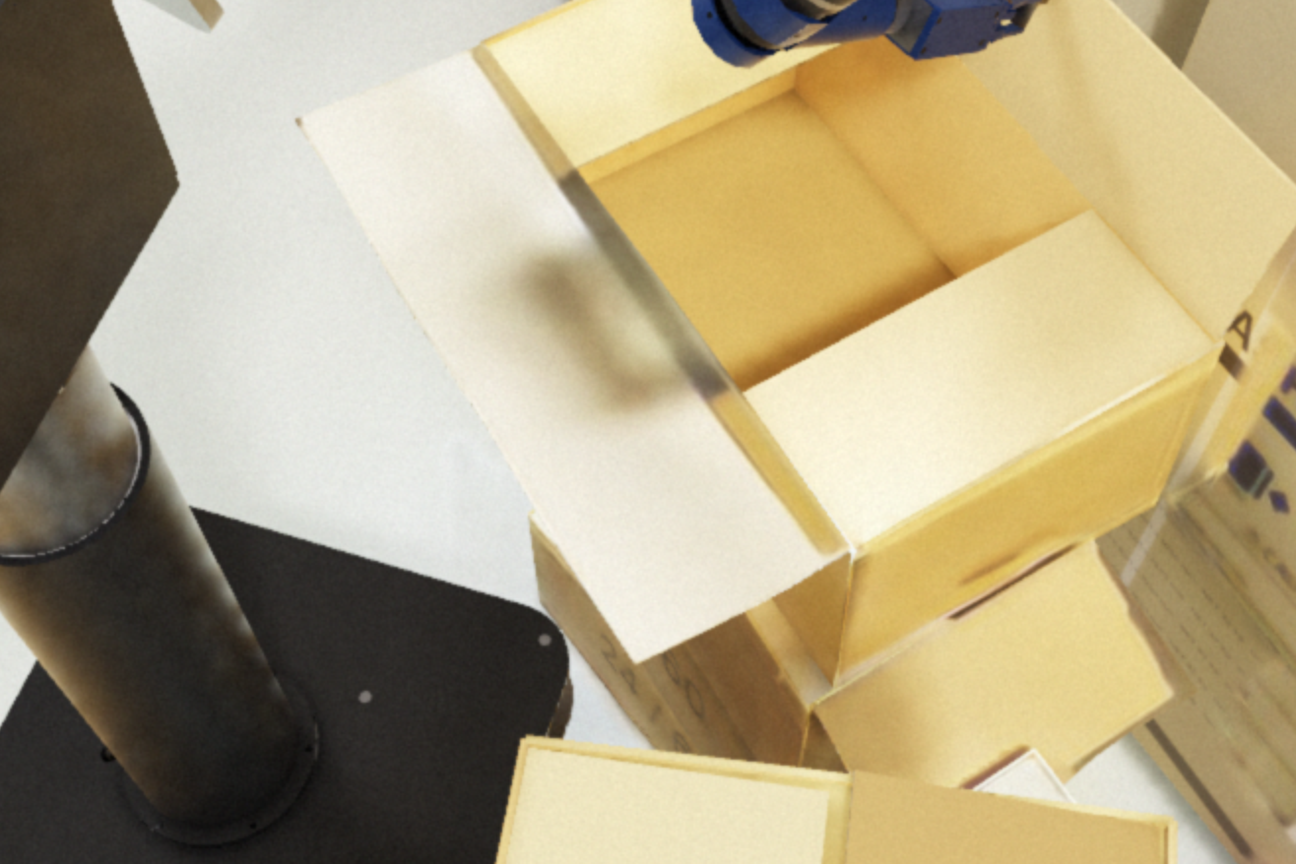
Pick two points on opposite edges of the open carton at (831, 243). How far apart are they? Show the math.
Actual size ≈ 55.1 cm
Edges: (503, 456), (1148, 38)
Size in the image = √((1148 − 503)² + (456 − 38)²) = 769 px
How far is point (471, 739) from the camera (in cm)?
174.9
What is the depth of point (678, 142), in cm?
169.1
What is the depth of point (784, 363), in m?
1.561
